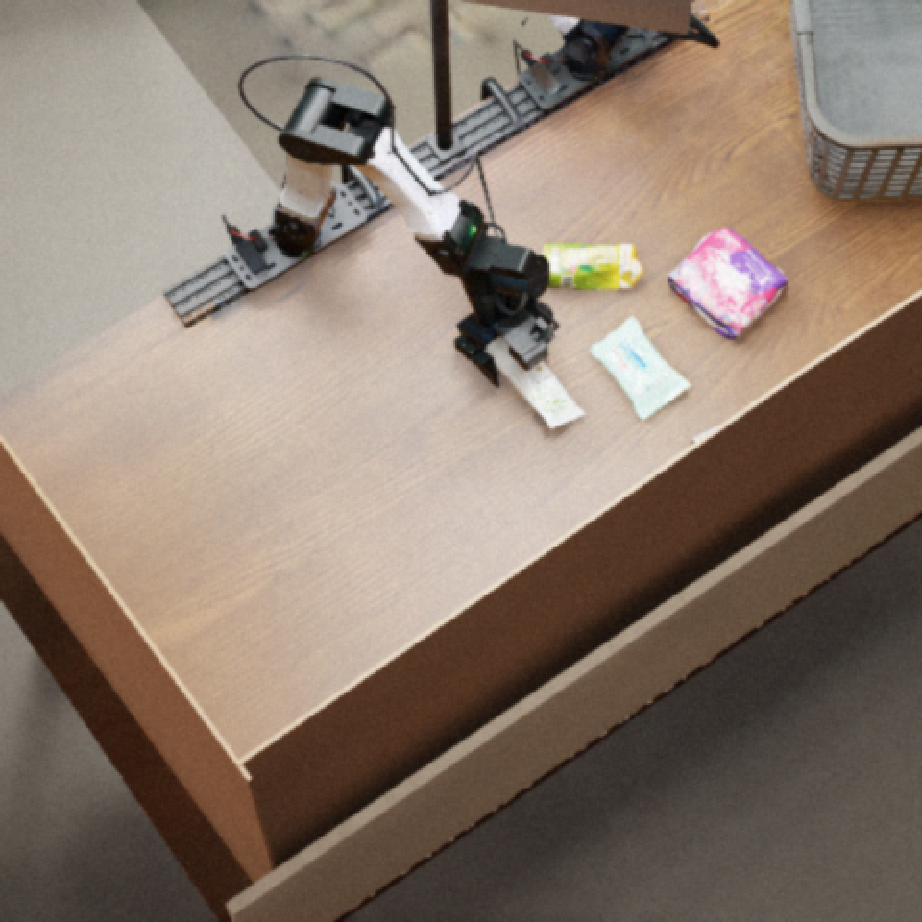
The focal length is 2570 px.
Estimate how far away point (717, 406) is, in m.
3.585
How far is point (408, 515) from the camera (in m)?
3.499
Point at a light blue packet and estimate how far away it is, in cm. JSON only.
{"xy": [632, 362], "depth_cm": 357.1}
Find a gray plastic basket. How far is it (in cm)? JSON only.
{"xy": [851, 137], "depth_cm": 343.4}
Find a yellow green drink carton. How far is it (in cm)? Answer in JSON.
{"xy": [609, 260], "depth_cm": 361.2}
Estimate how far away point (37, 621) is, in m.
3.413
